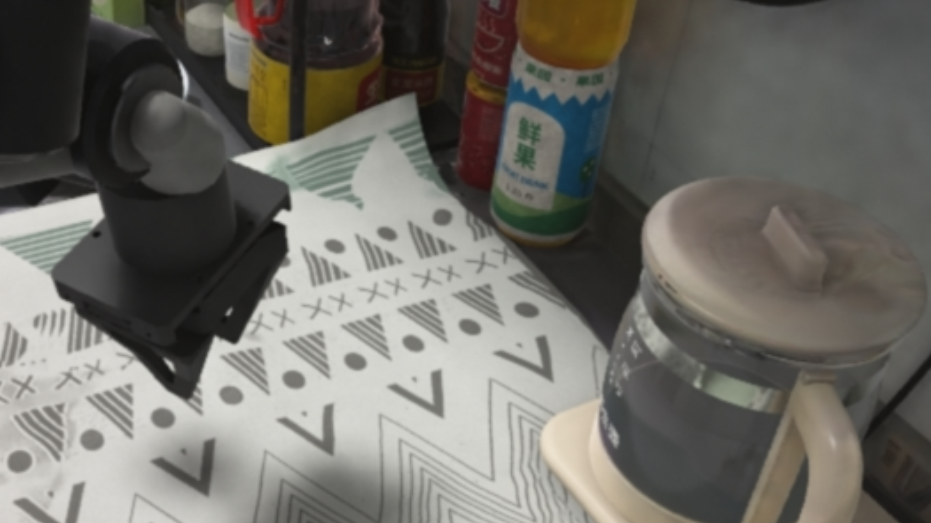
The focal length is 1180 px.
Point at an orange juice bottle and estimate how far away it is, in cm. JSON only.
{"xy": [582, 36], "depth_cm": 78.1}
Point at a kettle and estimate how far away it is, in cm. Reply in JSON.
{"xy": [704, 263], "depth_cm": 59.2}
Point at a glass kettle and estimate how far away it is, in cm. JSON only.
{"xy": [676, 422], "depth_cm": 61.3}
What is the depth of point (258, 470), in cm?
70.7
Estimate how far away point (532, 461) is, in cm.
73.2
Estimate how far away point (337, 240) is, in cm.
88.7
